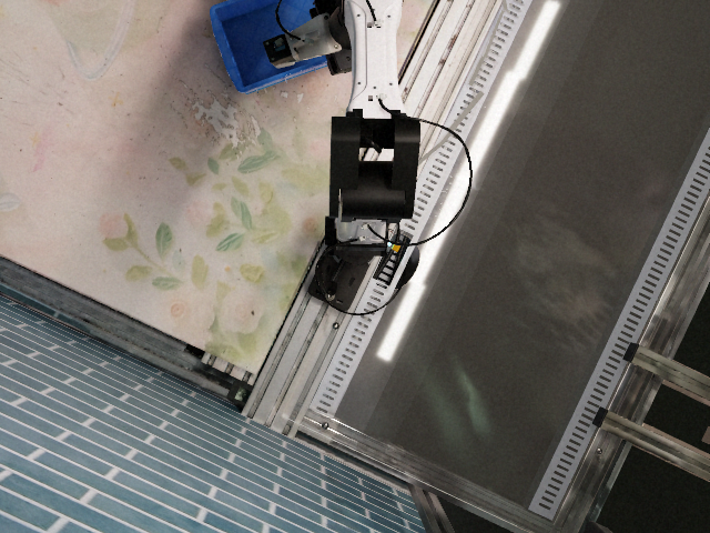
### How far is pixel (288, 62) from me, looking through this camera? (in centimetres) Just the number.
112.9

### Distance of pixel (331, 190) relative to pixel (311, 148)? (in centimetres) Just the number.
43.4

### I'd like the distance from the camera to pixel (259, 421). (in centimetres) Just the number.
131.3

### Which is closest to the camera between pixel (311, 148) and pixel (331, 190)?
pixel (331, 190)

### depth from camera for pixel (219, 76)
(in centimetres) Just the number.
130.5

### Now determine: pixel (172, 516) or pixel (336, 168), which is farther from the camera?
pixel (336, 168)

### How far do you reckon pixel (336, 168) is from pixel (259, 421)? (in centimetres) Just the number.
56.8

